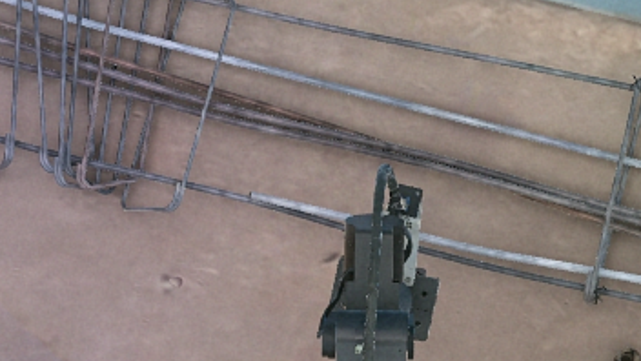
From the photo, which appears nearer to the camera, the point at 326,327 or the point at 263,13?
the point at 326,327

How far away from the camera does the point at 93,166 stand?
4533 millimetres

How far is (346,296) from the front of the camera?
4.00 metres

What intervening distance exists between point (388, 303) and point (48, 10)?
754 millimetres

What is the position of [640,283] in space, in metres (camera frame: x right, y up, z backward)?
(0.338, -0.109, -4.492)

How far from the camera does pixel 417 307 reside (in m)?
4.13

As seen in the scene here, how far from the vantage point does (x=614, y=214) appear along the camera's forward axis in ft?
14.86

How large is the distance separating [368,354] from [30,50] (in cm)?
83.5

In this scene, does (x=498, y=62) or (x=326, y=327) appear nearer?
(x=326, y=327)

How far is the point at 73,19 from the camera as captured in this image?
4590 mm

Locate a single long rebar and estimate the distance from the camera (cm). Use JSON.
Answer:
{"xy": [485, 252], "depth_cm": 449.5}

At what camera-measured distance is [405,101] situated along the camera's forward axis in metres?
4.57

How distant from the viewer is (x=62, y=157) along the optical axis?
4524 millimetres

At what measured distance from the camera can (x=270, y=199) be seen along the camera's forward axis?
449.6 cm

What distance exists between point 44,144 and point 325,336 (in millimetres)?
665

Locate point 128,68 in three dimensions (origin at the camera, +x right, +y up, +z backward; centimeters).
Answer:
(-20.8, 12.1, -458.2)

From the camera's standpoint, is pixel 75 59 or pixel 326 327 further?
pixel 75 59

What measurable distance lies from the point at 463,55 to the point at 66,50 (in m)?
0.43
